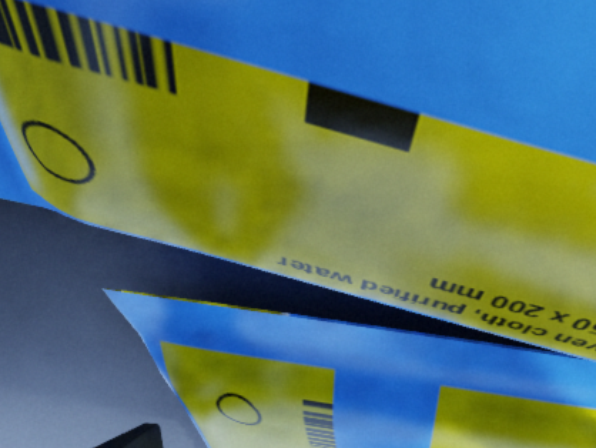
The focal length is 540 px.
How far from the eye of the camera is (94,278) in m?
0.101

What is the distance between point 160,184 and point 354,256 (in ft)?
0.069

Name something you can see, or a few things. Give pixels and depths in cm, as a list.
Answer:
- wipes packet (381, 414): 8.2 cm

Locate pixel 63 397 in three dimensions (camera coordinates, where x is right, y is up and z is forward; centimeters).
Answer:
(-5.8, -4.4, 14.4)

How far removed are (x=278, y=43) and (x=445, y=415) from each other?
61 millimetres

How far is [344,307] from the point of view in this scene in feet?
0.285

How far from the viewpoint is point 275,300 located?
3.56 inches

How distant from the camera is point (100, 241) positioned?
0.303ft

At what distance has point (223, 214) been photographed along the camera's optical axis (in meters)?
0.058

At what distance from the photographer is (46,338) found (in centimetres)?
12.2

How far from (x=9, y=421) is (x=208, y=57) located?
15.9cm

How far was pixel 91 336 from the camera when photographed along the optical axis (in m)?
0.116

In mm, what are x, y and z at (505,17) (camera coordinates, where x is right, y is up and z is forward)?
(14, 14, 36)

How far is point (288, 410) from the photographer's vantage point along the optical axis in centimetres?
8.7

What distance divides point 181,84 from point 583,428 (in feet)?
0.235
